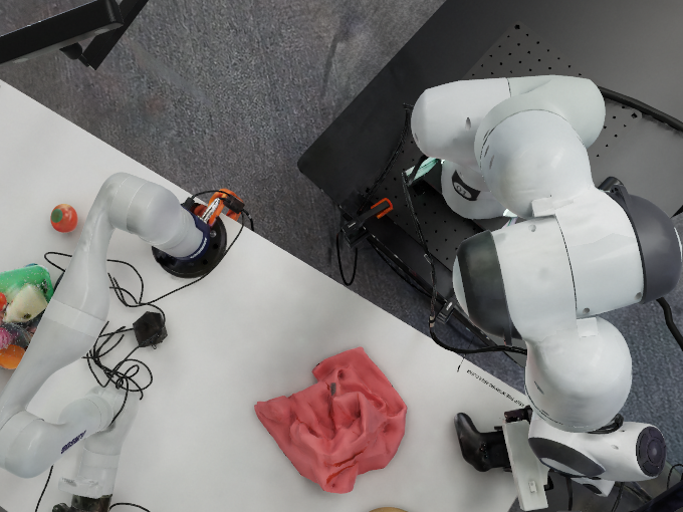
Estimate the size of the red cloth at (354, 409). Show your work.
Physical size ≈ 24.3 cm
Opposite edges: (288, 457), (391, 384)
Apparent size = √((391 − 288)² + (457 − 384)²) = 126 px
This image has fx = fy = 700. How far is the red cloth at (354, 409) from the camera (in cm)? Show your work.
Depth = focal length × physical size / apparent size = 700 × 24.3 / 126 = 135.0 cm
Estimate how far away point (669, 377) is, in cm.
195.9
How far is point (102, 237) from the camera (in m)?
1.145
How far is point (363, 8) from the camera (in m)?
2.259
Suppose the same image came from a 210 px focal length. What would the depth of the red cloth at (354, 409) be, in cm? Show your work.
Depth = focal length × physical size / apparent size = 210 × 24.3 / 126 = 40.5 cm
